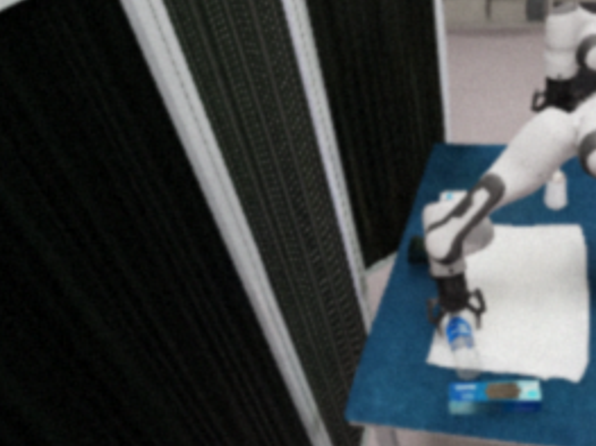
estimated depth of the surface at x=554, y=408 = 1.3m
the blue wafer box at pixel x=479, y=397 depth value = 1.3m
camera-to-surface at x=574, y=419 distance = 1.2m
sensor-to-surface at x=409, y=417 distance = 1.4m
